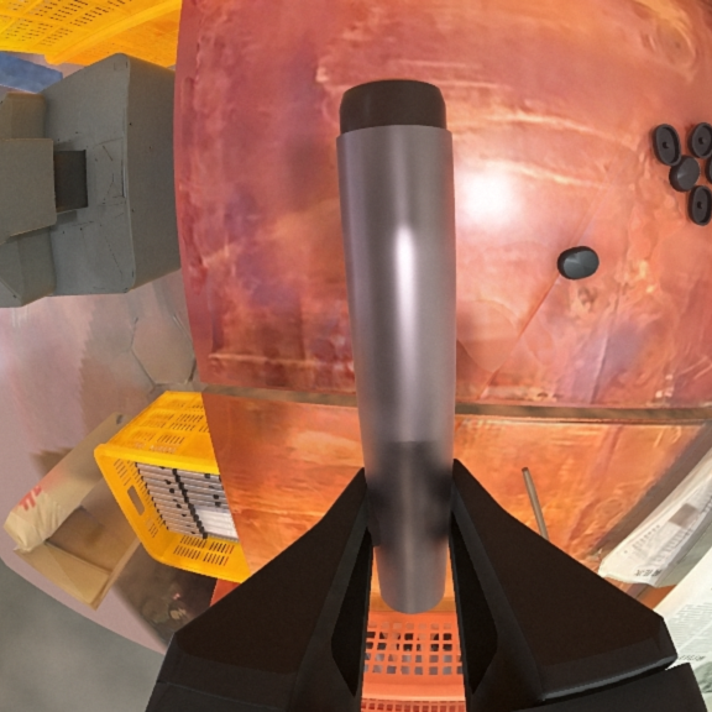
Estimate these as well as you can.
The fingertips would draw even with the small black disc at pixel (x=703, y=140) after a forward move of 7.8 cm.
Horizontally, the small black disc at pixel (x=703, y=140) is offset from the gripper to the right.
